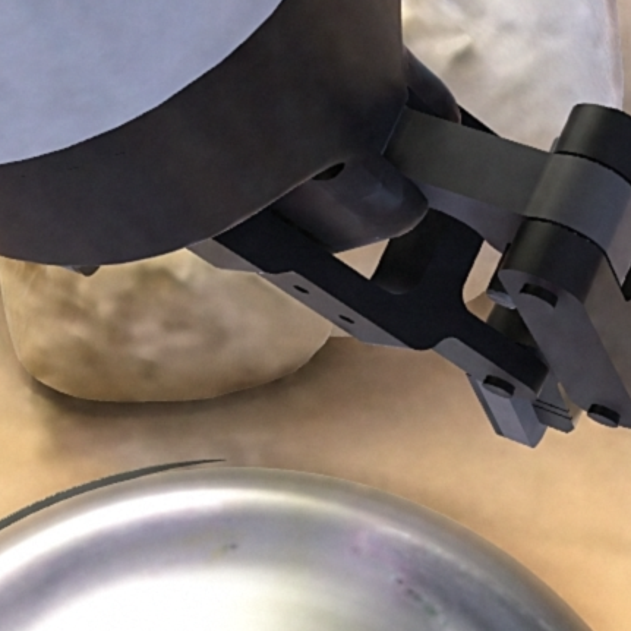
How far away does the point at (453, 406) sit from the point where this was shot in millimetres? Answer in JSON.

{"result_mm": 609}

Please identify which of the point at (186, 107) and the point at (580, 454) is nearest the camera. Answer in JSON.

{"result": "point at (186, 107)"}

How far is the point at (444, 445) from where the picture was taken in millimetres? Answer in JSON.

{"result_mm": 604}

